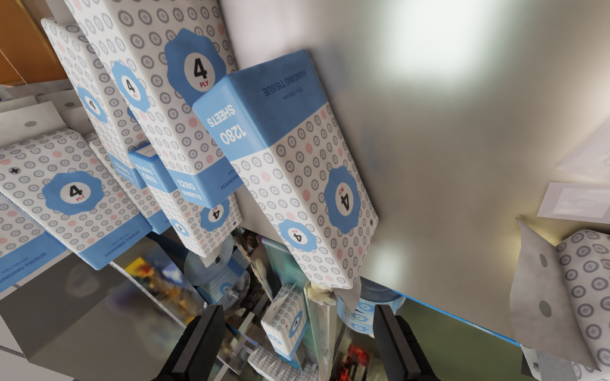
Determine whether the small translucent packet near column 585, row 195 or the spot at pixel column 145, row 308 is closer to the camera.

Comparing the small translucent packet near column 585, row 195 and the spot at pixel column 145, row 308, the smaller distance from the camera belongs to the small translucent packet near column 585, row 195.

Is it the case that the spot at pixel column 108, row 343 is closer to the camera than the spot at pixel column 219, row 315?

No

I want to know how far the spot at pixel column 288, row 94 is from the camera. Roughly is fine.

The spot at pixel column 288, row 94 appears at a camera distance of 26 cm.

Checking: how far is the spot at pixel column 279, row 128 from my camera right now? Roughly is fine.

From the viewpoint of this photo, the spot at pixel column 279, row 128 is 24 cm away.

From the camera, how far is the spot at pixel column 131, row 156? Roughly is fine.

The spot at pixel column 131, row 156 lies at roughly 42 cm from the camera.

Tell me how far it is between the small translucent packet near column 585, row 195 and the spot at pixel column 219, row 315. Roughly is fine.

The 3D distance between the small translucent packet near column 585, row 195 and the spot at pixel column 219, row 315 comes to 39 cm.

